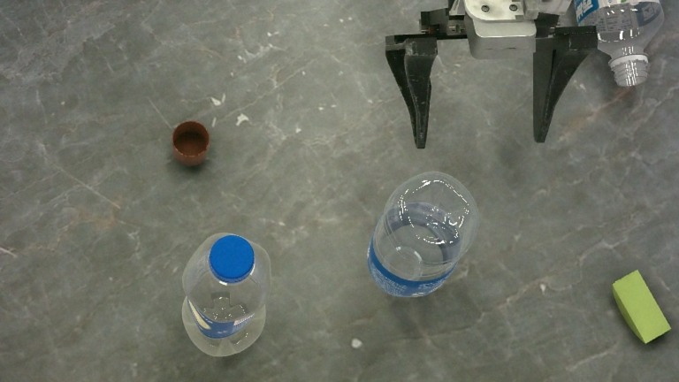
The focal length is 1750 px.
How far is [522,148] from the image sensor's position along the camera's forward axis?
4.691ft

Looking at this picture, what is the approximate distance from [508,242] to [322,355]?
17.7 cm

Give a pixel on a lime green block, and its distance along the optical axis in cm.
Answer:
(638, 302), 139.1 cm

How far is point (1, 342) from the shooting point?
1353mm

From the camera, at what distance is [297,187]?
1.405m

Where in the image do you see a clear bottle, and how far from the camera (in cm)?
(400, 239), 119.2 cm

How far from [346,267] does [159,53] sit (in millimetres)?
231

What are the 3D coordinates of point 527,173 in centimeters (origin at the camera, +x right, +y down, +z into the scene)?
(15.3, -1.4, 142.5)

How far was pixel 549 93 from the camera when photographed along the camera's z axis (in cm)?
128.1

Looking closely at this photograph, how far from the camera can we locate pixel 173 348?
136.5 centimetres

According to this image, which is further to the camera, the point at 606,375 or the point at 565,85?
the point at 606,375

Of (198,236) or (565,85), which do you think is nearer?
(565,85)

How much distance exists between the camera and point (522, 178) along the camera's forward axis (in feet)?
4.672

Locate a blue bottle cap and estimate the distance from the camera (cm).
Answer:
(229, 253), 114.9 cm

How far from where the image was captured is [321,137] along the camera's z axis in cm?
141.6

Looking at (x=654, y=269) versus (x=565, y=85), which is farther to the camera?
(x=654, y=269)

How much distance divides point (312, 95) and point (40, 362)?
0.305 meters

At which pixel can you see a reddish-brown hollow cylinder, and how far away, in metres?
(189, 149), 1.402 metres

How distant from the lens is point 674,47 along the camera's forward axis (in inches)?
57.61

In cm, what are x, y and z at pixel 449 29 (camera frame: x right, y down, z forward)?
(7.7, -11.3, 122.0)

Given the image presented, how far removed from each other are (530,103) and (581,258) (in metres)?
0.135
